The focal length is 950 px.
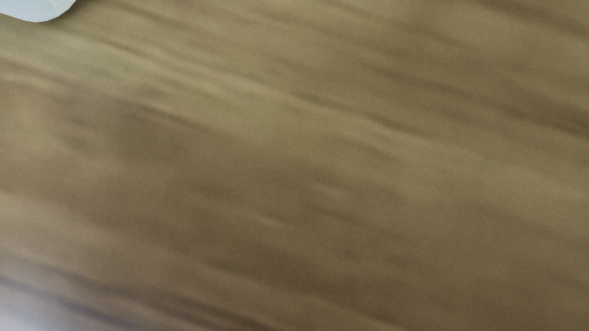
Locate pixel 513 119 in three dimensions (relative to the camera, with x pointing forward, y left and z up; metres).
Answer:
(0.190, -0.043, 0.009)

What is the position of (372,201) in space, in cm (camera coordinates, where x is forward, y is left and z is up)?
(18.7, -1.5, -0.7)

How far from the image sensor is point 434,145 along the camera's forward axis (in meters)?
0.189

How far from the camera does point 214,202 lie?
18.5 cm

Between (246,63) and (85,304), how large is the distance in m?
0.056

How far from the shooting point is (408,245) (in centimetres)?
18.7

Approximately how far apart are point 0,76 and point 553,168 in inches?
4.33

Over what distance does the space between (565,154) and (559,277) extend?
0.024 meters

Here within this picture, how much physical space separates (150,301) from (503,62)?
0.084 m

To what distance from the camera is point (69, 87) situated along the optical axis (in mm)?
185

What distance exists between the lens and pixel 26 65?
18.5 centimetres

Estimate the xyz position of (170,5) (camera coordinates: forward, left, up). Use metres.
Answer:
(0.188, 0.025, 0.032)

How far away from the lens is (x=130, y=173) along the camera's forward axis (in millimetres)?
184

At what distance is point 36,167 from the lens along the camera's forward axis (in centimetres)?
18.3

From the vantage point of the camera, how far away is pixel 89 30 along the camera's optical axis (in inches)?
7.33

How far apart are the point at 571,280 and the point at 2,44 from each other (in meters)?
0.120

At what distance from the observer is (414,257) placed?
0.186 m
